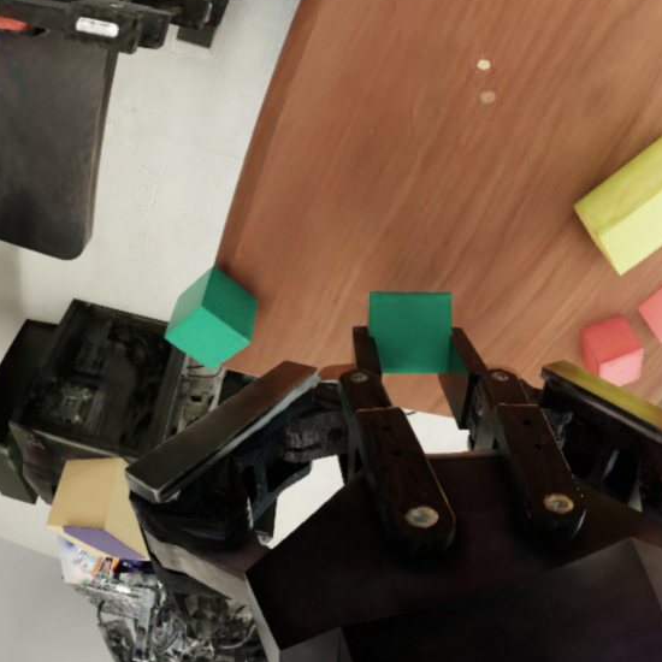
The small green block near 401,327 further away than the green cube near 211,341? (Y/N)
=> N.
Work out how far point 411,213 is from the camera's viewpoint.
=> 193 mm.
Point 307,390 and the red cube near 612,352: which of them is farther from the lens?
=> The red cube near 612,352.
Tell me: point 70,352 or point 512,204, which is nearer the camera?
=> Point 512,204.
